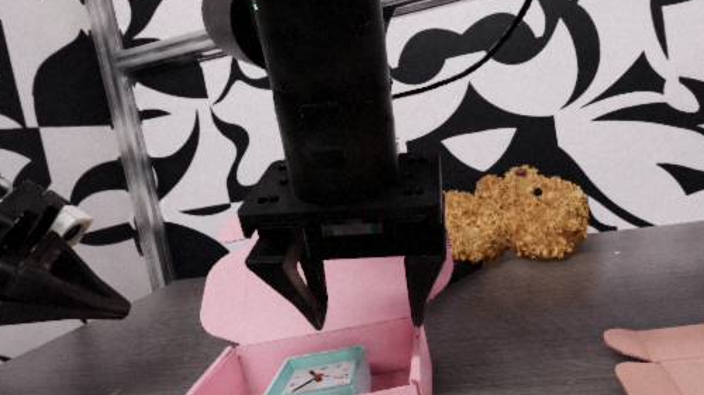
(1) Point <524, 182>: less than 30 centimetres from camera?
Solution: no
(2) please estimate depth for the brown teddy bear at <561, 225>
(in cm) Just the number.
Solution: 53.1
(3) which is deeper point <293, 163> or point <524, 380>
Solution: point <524, 380>
